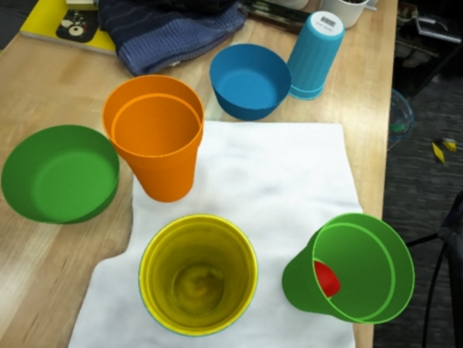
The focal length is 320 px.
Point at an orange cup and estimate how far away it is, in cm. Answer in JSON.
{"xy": [160, 142], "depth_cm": 39.9}
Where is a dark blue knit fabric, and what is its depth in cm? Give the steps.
Position in the image: (166, 43)
Edges: (159, 70), (170, 12)
Apparent size = √((170 − 159)² + (70 − 12)²) = 59 px
Real size ≈ 9.1 cm
Depth = focal length × real size ÷ apparent size = 320 × 9.1 ÷ 59 = 49.4 cm
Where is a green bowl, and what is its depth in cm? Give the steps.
Position in the image: (41, 163)
Edges: (60, 125), (60, 224)
Apparent size = 224 − 125 = 99 px
Real size ≈ 11.7 cm
Depth = focal length × real size ÷ apparent size = 320 × 11.7 ÷ 99 = 37.8 cm
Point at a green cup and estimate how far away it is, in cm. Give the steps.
Position in the image: (377, 294)
Edges: (298, 254), (413, 281)
Apparent size = √((413 − 298)² + (281 − 254)²) = 118 px
Real size ≈ 10.0 cm
Depth = focal length × real size ÷ apparent size = 320 × 10.0 ÷ 118 = 27.1 cm
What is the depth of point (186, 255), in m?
0.338
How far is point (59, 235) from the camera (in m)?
0.372
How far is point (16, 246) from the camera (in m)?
0.360
